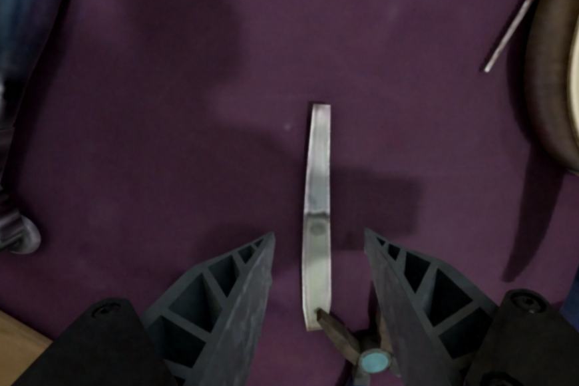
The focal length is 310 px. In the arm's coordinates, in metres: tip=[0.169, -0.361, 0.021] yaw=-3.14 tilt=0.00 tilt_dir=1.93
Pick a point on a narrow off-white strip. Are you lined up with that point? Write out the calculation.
Narrow off-white strip: at (318, 282)
Going straight down, the gripper lands at: (319, 239)
Error right in the picture ≈ -0.001 m
Error up in the picture ≈ -0.022 m
Picture right, in the arm's axes = (cos(yaw), sin(yaw)) = (cos(-3.14), sin(-3.14)) = (-1.000, -0.002)
Picture up, in the arm's axes = (-sin(yaw), cos(yaw)) = (0.002, -1.000)
Move = error right · picture right + error up · picture up = -0.001 · (-1.000, -0.002) + (-0.022) · (0.002, -1.000) = (0.001, 0.022) m
New position = tip + move = (0.169, -0.361) + (0.001, 0.022) = (0.170, -0.339) m
Distance to move = √(0.001² + 0.022²) = 0.022 m
Lined up (within 0.02 m)? 0.022 ≥ 0.02, so no
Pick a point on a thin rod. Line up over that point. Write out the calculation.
Thin rod: at (504, 42)
Going straight down, the gripper lands at: (319, 239)
Error right in the picture ≈ 0.064 m
Error up in the picture ≈ 0.074 m
Picture right, in the arm's axes = (cos(yaw), sin(yaw)) = (cos(-3.14), sin(-3.14)) = (-1.000, -0.002)
Picture up, in the arm's axes = (-sin(yaw), cos(yaw)) = (0.002, -1.000)
Move = error right · picture right + error up · picture up = 0.064 · (-1.000, -0.002) + 0.074 · (0.002, -1.000) = (-0.064, -0.074) m
New position = tip + move = (0.169, -0.361) + (-0.064, -0.074) = (0.105, -0.435) m
Distance to move = √((-0.064)² + (-0.074)²) = 0.098 m
Lined up before moving (within 0.02 m)? 0.098 ≥ 0.02, so no
